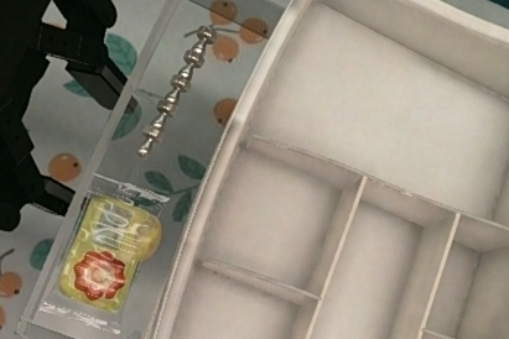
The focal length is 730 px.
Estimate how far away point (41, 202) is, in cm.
34.7
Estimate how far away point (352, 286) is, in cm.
34.6
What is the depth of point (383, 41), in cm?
37.0
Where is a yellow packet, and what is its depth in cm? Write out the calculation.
Location: (99, 259)
Endpoints: (79, 322), (137, 186)
Span in pixels = sqrt((137 - 79)**2 + (322 - 186)**2) = 148 px
Physical span ~ 7.3 cm
Distance from the camera = focal length * physical span / span in pixels = 730 * 7.3 / 148 = 36.0 cm
